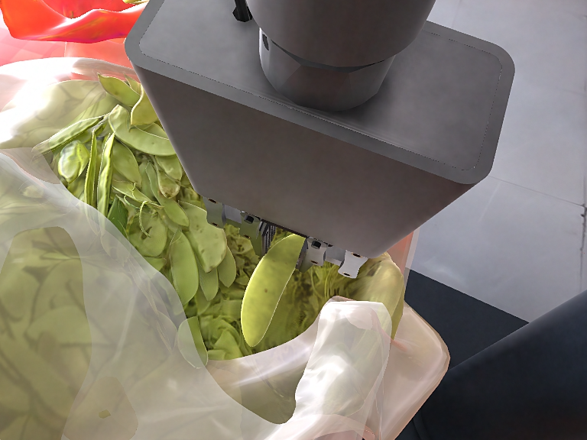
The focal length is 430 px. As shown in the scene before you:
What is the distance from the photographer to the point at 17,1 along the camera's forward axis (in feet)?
1.428

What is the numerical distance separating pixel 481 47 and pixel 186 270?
30.3 centimetres

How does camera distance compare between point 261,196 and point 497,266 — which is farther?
point 497,266

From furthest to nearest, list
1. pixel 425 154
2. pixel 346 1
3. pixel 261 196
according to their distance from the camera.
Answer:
pixel 261 196 → pixel 425 154 → pixel 346 1

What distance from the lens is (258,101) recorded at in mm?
106

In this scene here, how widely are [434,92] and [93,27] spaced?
1.409 ft

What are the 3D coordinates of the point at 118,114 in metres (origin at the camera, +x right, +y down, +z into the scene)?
(-0.169, -0.102, 0.411)

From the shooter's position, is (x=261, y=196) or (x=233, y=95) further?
(x=261, y=196)

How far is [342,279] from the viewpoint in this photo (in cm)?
42.7

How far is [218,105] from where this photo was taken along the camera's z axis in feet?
0.362

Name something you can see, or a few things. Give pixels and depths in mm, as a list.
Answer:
- green pea pod (261, 298): 300 mm
- loose pea pod (117, 119): 408 mm

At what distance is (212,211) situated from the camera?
0.745ft

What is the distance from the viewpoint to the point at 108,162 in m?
0.368

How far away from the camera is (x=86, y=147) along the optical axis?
0.402 m

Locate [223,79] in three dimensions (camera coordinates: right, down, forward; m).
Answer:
(-0.018, -0.035, 0.107)

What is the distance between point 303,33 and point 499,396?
24.08 inches

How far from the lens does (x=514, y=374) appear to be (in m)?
0.523

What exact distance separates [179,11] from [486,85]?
8.3cm
